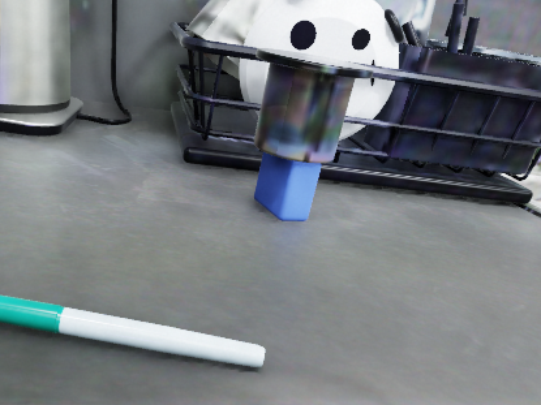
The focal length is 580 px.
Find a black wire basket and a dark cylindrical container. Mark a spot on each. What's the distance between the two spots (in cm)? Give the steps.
Black wire basket: at (484, 124), depth ≈ 54.6 cm
Dark cylindrical container: at (288, 133), depth ≈ 40.5 cm
Offset in the image plane ≈ 21.4 cm
Depth offset = 54.6 − 40.5 = 14.1 cm
Total distance = √(offset in the image plane² + depth offset²) = √(21.4² + 14.1²) = 25.6 cm
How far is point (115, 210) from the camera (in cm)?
40.4
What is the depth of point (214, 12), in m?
0.551
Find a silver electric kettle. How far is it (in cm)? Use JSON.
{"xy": [8, 44], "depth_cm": 52.3}
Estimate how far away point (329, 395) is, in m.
0.245
